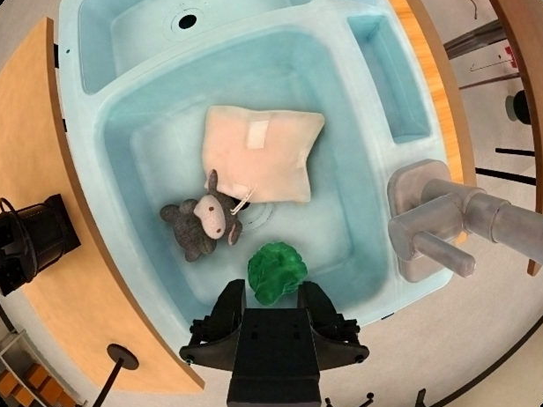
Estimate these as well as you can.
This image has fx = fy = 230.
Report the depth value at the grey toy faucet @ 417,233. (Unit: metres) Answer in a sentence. The grey toy faucet @ 417,233 sits 0.090 metres from the camera.
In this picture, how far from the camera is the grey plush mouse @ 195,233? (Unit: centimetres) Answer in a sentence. The camera sees the grey plush mouse @ 195,233 at a depth of 18.2 centimetres.
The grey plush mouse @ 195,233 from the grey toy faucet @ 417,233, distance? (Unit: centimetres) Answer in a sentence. The grey toy faucet @ 417,233 lies at a distance from the grey plush mouse @ 195,233 of about 15.8 centimetres.
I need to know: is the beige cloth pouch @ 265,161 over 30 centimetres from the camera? No
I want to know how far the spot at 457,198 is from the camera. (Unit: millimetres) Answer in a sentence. Relative to the camera, the spot at 457,198 sits at a depth of 94 millimetres.
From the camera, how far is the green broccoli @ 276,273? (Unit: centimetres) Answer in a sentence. In this image, the depth of the green broccoli @ 276,273 is roughly 17.1 centimetres.
